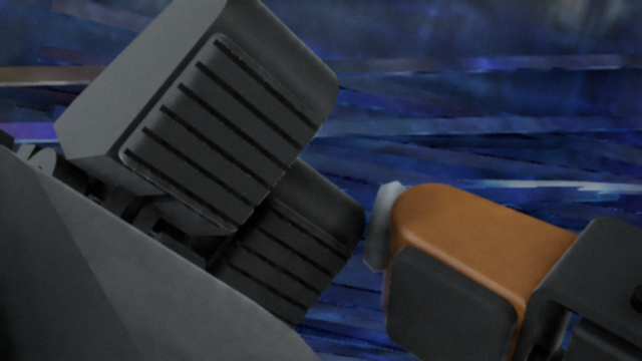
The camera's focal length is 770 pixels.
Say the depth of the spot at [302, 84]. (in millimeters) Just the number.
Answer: 105
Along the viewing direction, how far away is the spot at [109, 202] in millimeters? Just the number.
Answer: 104
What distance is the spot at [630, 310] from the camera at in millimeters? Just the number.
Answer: 103
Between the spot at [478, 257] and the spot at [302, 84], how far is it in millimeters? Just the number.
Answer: 39
